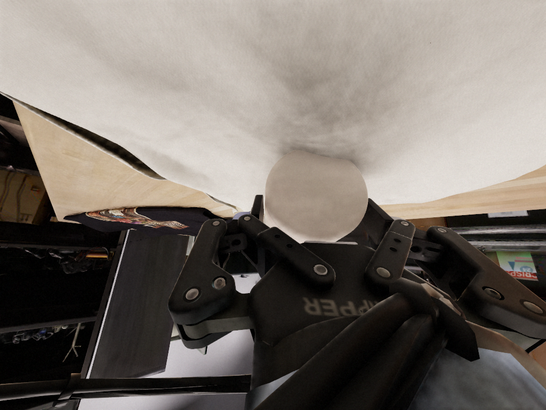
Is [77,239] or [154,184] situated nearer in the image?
[154,184]

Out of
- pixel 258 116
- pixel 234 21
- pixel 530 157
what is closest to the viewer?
pixel 234 21

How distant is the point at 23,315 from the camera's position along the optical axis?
0.98 metres

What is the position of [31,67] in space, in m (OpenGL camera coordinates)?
(-0.123, 0.070, -0.089)

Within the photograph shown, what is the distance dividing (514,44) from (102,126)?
243 mm

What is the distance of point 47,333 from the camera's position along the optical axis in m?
1.12

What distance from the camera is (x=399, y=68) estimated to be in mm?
80

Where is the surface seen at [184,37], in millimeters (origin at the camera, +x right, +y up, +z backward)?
(-40, 75, -78)

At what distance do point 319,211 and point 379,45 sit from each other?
9.2 centimetres

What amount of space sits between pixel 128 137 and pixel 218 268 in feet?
0.49

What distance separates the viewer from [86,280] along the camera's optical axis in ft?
4.14

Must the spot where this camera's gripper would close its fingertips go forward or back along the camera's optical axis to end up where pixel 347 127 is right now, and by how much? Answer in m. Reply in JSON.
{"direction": "back", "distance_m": 0.056}

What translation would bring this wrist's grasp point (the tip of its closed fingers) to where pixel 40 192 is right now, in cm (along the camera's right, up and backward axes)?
(-134.4, 6.2, -81.7)

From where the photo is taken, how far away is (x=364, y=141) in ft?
0.41

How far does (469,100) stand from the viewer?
106 millimetres

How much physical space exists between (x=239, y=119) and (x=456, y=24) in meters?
0.11

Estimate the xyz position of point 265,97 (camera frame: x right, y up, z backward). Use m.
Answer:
(-0.004, 0.059, -0.096)

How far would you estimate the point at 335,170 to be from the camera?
14.3 centimetres

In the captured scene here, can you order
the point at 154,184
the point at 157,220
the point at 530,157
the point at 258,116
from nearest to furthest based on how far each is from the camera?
the point at 258,116 → the point at 530,157 → the point at 154,184 → the point at 157,220

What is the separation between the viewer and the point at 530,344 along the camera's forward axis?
6.4cm

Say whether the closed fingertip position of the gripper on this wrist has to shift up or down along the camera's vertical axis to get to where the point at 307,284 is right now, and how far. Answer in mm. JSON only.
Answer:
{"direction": "down", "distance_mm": 38}

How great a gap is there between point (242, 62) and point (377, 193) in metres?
0.23

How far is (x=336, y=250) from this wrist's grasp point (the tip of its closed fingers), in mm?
83

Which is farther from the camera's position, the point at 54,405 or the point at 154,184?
the point at 154,184

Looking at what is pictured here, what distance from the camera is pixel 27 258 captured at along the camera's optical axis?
40.38 inches

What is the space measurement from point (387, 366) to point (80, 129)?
22.3 cm

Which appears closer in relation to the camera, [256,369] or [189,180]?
[256,369]
